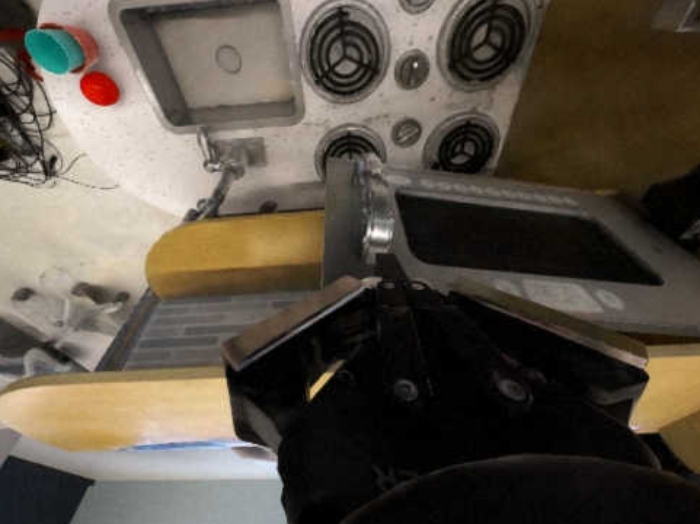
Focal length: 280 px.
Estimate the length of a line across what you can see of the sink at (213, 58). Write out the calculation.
True size ≈ 25.4 cm
Edge pixels: (132, 67), (296, 49)
Size in the image = sqrt((296 - 132)^2 + (67 - 49)^2) = 165 px
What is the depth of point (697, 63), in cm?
23.0
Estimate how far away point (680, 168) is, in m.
0.246
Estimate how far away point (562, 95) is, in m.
0.372
